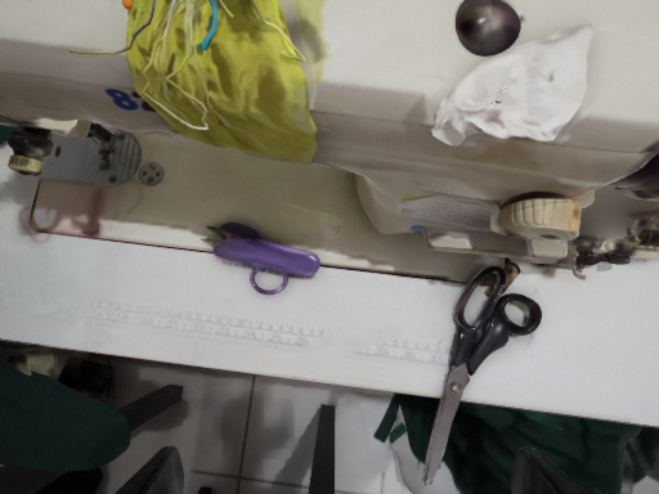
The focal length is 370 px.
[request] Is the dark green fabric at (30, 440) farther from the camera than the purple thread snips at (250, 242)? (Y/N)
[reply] Y
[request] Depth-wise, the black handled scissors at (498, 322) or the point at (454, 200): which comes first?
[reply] The point at (454, 200) is in front.
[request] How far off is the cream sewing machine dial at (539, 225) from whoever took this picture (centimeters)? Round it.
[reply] About 22 cm.
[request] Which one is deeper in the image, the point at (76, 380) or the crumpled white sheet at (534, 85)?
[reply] That's the point at (76, 380).
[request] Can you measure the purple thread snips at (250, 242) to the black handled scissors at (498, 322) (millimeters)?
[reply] I get 249 mm.
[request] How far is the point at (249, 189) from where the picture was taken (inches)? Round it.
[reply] 15 in from the camera.
